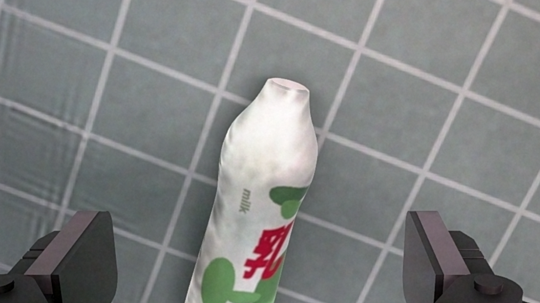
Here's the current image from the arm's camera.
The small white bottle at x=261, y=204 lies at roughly 27.7 cm from the camera.
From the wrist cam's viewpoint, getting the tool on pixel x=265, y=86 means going up.
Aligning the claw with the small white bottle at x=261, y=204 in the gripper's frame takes 0.5 cm left and 2.7 cm down.
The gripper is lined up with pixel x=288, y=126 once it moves 0.5 cm right and 0.3 cm up.
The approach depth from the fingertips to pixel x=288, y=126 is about 10.7 cm.
